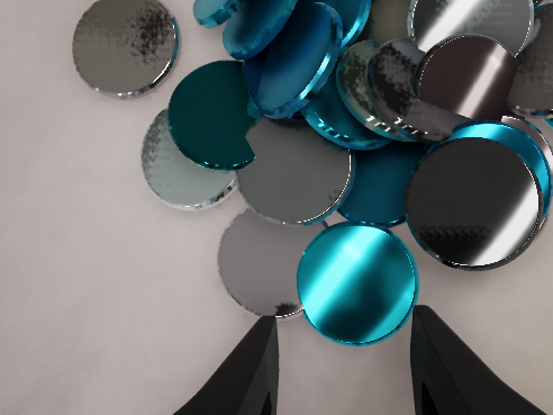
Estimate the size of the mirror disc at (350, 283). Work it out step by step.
Physical size ≈ 2.7 cm
Edges: (296, 271), (418, 299)
Size in pixels = √((418 − 296)² + (299 − 271)²) = 125 px
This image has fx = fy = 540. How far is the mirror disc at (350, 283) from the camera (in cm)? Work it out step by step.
Depth = focal length × physical size / size in pixels = 540 × 2.7 / 125 = 11.7 cm
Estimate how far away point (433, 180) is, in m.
0.112
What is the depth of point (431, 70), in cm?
11.6
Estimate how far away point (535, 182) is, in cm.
10.8
